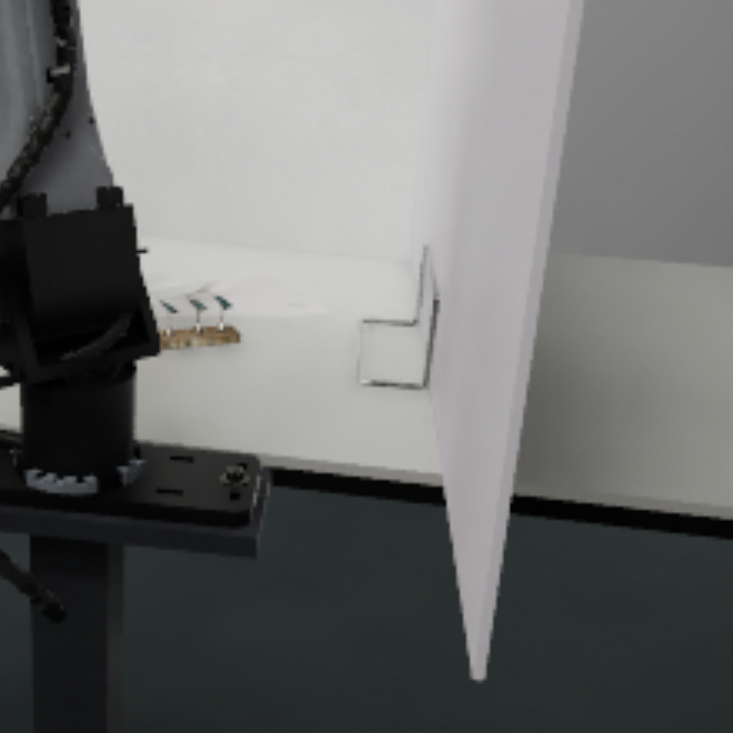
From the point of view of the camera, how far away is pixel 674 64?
7.162ft

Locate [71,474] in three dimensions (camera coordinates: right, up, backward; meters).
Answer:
(-0.156, -0.057, -0.562)

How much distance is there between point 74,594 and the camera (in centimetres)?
59.8

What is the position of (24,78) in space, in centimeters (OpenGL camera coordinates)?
(-16.8, 14.2, -52.0)

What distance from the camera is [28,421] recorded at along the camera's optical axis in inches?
22.04

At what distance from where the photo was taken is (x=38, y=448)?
56.0 centimetres

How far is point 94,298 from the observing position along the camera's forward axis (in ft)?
1.82

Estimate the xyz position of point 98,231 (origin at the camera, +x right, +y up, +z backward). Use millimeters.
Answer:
(-139, 70, -550)

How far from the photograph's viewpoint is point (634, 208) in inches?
89.85

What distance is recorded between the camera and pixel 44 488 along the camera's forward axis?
1.834 feet

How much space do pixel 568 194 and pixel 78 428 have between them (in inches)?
72.56

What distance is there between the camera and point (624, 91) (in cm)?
220.0

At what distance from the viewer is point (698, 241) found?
230.7 cm
